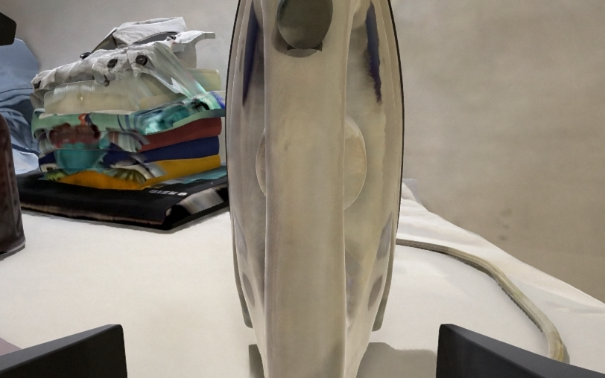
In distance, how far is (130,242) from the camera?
0.476m

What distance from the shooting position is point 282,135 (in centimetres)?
14.3

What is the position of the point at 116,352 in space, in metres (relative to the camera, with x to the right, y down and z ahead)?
(-0.037, 0.032, 0.100)

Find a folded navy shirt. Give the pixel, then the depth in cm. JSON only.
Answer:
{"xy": [172, 151], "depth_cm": 60.6}

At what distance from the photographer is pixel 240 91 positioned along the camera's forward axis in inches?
8.47

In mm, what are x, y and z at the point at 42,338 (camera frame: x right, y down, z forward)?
(-155, 89, 299)

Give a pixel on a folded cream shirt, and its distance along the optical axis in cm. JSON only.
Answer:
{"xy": [121, 90], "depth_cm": 54.6}

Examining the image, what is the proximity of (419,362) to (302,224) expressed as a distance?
0.148m

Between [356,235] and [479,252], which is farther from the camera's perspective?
[479,252]

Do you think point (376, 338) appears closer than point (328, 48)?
No

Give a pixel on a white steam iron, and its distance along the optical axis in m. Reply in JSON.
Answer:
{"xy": [337, 124], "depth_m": 0.146}

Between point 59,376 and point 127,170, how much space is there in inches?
20.48

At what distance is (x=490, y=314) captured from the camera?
1.016ft

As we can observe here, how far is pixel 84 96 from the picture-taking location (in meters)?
0.570

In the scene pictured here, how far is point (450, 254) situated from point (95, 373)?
35.2cm

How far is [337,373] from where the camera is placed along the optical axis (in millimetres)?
177

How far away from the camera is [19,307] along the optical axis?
0.343 meters

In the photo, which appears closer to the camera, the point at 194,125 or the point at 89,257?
the point at 89,257

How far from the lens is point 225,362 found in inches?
10.51

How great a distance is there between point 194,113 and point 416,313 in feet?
1.230

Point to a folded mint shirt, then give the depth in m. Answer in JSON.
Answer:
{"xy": [156, 117], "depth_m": 0.538}
